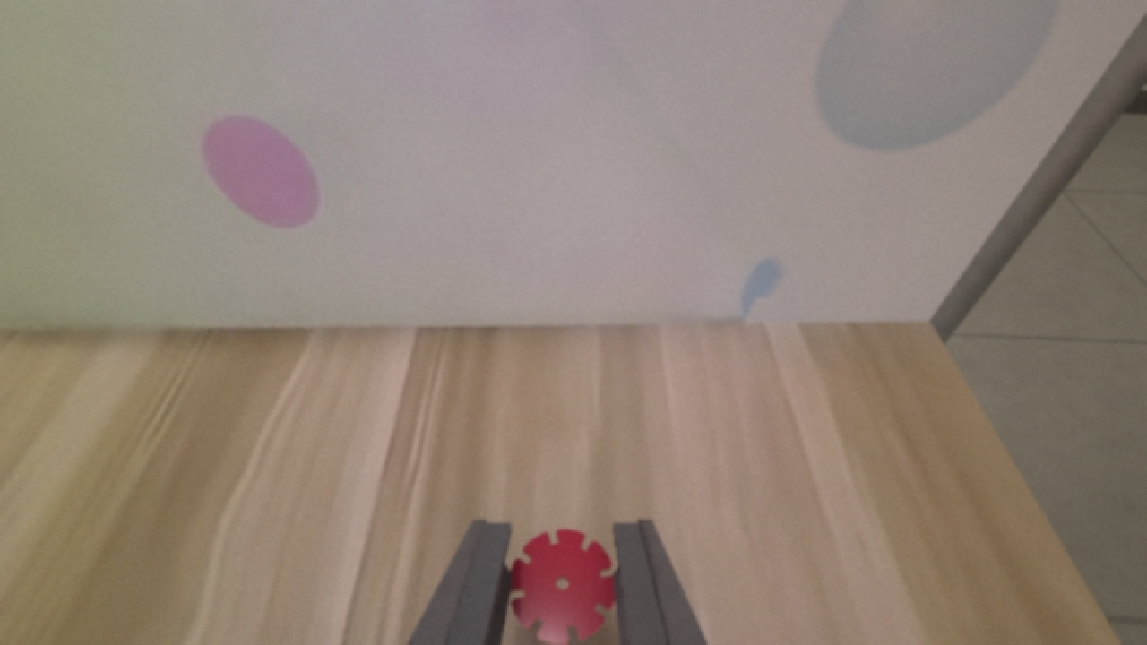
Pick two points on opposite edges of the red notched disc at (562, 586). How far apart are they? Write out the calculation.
True size ≈ 3.0 cm
Edges: (511, 586), (612, 586)
Size in pixels = 612 - 511 = 101 px
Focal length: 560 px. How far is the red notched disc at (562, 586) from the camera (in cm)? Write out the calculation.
Depth = focal length * true size / size in pixels = 560 * 3.0 / 101 = 16.6 cm
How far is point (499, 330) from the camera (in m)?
0.32
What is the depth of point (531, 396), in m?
0.29
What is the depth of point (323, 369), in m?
0.30
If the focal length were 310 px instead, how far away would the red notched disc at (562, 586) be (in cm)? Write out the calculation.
Depth = focal length * true size / size in pixels = 310 * 3.0 / 101 = 9.2 cm
